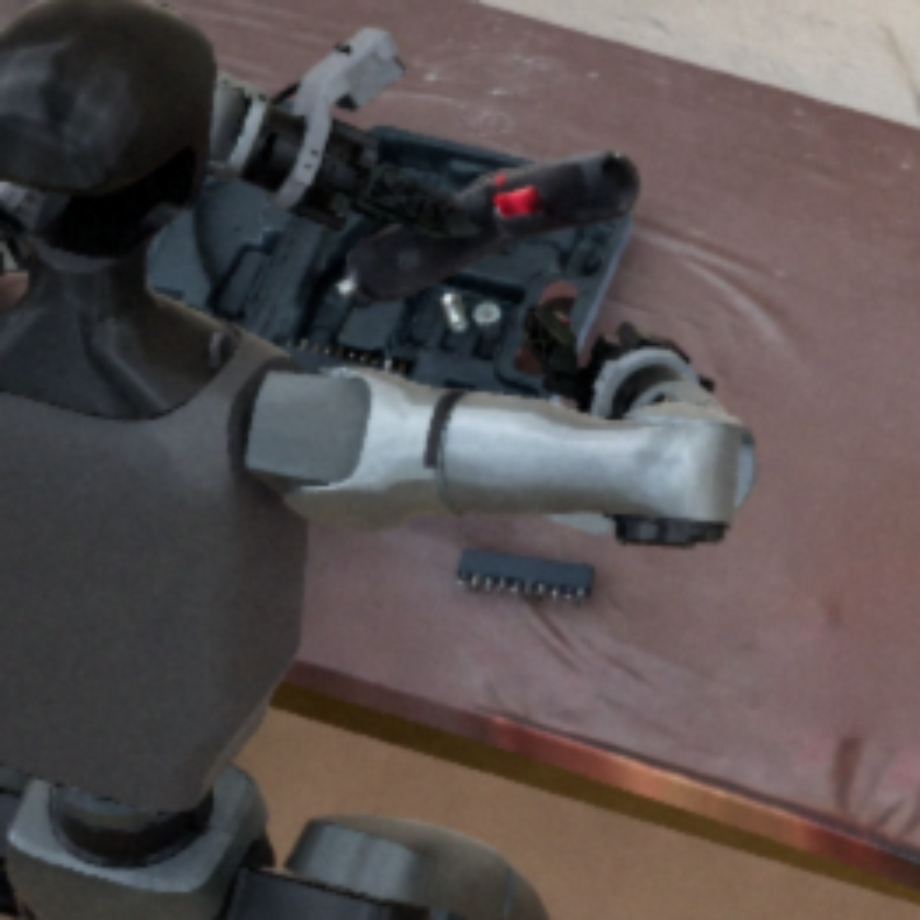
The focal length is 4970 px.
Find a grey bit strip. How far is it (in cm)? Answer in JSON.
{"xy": [568, 575], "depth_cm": 297.7}
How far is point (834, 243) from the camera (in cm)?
314.3
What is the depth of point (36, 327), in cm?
261.7
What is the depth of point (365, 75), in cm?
296.8
